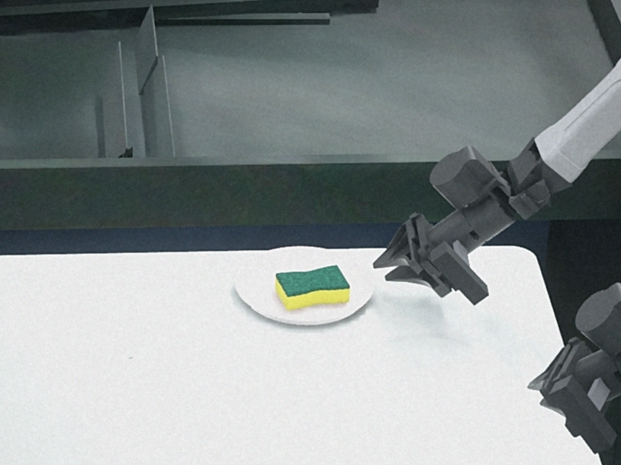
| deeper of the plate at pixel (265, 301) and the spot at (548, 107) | spot at (548, 107) |
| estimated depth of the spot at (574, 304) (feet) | 16 |
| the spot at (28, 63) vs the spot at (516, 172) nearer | spot at (516, 172) |
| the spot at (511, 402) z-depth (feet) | 12 |
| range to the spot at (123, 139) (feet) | 14 |
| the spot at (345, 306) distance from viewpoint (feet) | 13 |
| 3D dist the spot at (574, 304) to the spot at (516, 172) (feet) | 4 |
